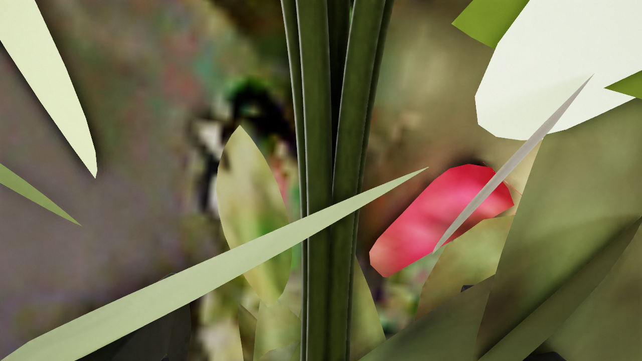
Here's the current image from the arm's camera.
Prompt: Compute the depth of the green leafy plant near [346, 96] in camera coordinates.
A. 83 mm
B. 38 mm
C. 56 mm
Response: A

Prompt: The point at [638, 264] is it farther from camera than the point at [13, 56]?
A. Yes
B. No
Response: B

Prompt: Tell me the distance between the camera and the point at [584, 348].
A. 60 mm
B. 85 mm
Response: B

Prompt: How far away from the viewer does the point at [624, 121] sit?
A. 83 mm
B. 120 mm
C. 57 mm
D. 39 mm
Response: A

Prompt: the depth at the point at [460, 312]?
A. 246 mm
B. 153 mm
C. 96 mm
Response: C

Prompt: What depth would a depth sensor at the camera report for the point at [505, 359]?
A. 73 mm
B. 39 mm
C. 138 mm
D. 20 mm
Response: A

Prompt: How far from the green leafy plant near [346, 96] is the point at [13, 56]?
A. 76 mm
B. 127 mm
C. 45 mm
D. 27 mm
Response: A

